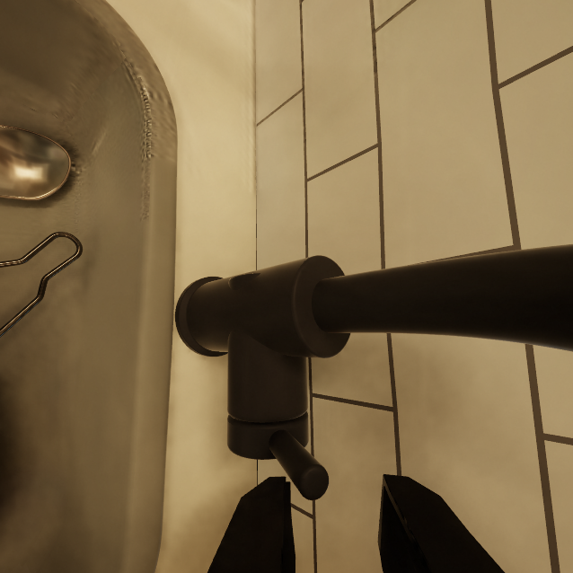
Estimate the camera's range to the spot at <42, 174>. Use cm. ~14.3 centimetres.
Estimate depth: the spot at <299, 76>. Use cm. ~14.6 centimetres.
How far would I have to move to get from the spot at <161, 478> to the spot at <240, 303> in a straight line, in cm? ~7.4 centimetres.
Determine whether the spot at <161, 478> is located at a distance greater than 6.7 centimetres from the camera. Yes.
Pick the nearer of the spot at <64, 350> and the spot at <240, 303>. The spot at <240, 303>.
Please compare the spot at <468, 351> and the spot at <105, 137> and say which is nearer to the camera. The spot at <468, 351>.
how far away is the spot at <299, 76> from the spot at <105, 137>
Use cm. ~10.1 centimetres.
